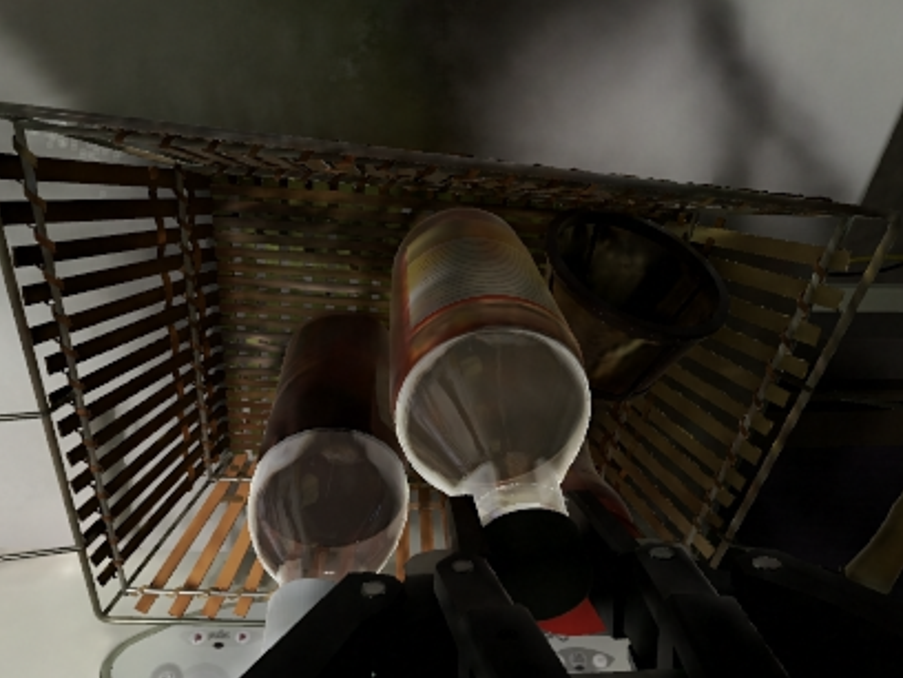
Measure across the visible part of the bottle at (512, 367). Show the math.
Real span ≈ 6.6 cm
Edge pixels: (390, 367), (584, 367)
Apparent span = 584 - 390 = 194 px
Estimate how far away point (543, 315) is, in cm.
20.3
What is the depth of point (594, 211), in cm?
30.3
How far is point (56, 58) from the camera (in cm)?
26.5
